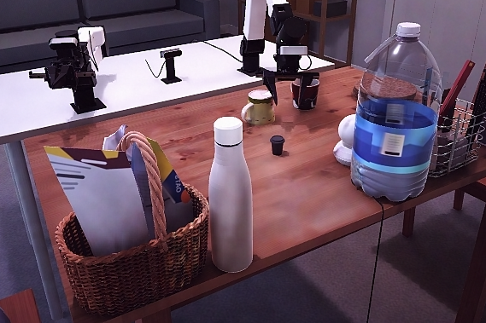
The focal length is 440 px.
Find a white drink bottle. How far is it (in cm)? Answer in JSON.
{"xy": [234, 188], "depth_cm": 66.2}
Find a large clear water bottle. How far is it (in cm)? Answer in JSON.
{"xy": [397, 100], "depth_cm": 80.1}
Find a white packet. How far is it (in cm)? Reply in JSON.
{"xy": [100, 184], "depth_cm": 59.2}
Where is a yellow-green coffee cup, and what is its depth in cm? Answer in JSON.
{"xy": [264, 107], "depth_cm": 122.4}
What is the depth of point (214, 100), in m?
1.423
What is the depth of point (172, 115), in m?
1.328
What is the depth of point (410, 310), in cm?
154.9
